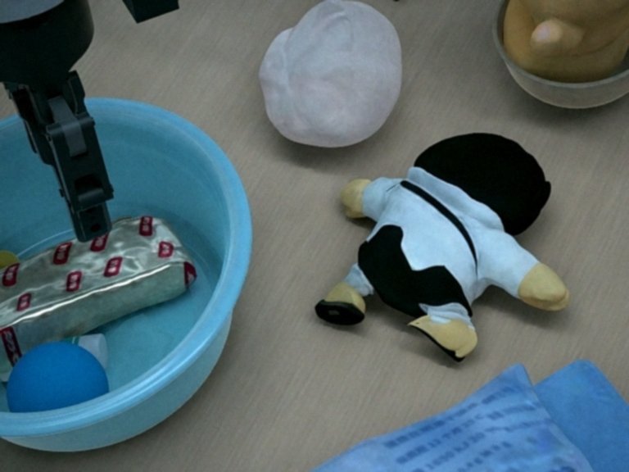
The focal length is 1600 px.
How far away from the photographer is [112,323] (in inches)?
41.20

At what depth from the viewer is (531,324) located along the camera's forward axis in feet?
3.273

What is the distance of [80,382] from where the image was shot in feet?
3.153

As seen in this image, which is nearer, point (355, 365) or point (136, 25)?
point (355, 365)

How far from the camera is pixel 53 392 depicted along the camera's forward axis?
954mm

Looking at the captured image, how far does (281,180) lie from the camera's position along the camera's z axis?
1.098m

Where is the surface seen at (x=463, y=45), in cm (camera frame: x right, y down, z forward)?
(10.7, -13.6, 114.3)

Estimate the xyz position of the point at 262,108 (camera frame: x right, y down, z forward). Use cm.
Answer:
(-3.7, -9.1, 114.0)

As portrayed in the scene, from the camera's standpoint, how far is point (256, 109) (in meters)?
1.140

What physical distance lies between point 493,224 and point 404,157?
0.403ft

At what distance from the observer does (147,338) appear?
3.395ft

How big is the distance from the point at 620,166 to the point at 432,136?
130 millimetres

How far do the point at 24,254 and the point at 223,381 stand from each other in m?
0.181

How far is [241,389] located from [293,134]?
0.181 metres

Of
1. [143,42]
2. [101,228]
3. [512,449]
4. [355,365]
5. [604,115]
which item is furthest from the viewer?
[143,42]

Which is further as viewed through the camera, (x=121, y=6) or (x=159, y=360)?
(x=121, y=6)

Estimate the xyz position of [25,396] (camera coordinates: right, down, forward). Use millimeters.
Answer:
(-173, 96, 958)

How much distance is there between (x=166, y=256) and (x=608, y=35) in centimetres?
31.5

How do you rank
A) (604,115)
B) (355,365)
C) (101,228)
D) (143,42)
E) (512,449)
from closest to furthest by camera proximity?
(512,449)
(101,228)
(355,365)
(604,115)
(143,42)

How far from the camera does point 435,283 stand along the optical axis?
980 millimetres

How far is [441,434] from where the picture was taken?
86.3 centimetres

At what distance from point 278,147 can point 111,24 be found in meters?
0.191

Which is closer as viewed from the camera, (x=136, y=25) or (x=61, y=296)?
(x=61, y=296)
